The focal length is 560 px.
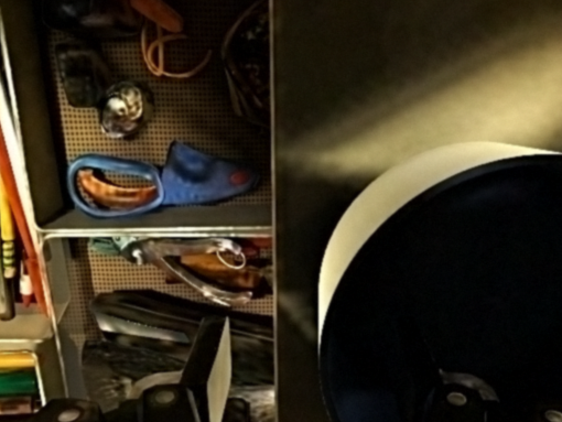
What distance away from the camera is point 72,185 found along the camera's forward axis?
35.9 cm

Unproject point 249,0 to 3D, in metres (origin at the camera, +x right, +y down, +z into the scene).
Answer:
(-0.019, -0.130, 0.353)

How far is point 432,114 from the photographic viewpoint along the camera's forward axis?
0.18 metres

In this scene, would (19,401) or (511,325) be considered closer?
(511,325)

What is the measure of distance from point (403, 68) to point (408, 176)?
0.04 metres

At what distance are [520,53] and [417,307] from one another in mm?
89

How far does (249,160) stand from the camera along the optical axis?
0.38 m

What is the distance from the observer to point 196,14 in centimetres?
35.4

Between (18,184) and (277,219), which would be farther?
(18,184)

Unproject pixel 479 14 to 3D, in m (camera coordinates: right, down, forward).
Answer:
(0.060, -0.059, 0.169)

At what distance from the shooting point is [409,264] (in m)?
0.19

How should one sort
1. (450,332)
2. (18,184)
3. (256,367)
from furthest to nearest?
(256,367) > (18,184) > (450,332)

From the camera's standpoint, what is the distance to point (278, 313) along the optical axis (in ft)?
0.65

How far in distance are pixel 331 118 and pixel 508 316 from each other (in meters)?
0.10

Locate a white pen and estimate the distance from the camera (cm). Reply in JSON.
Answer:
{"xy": [1, 104], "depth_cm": 31.9}

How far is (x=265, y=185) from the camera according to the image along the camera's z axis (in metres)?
0.39

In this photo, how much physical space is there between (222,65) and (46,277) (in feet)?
0.57

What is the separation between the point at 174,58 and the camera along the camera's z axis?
0.36 m
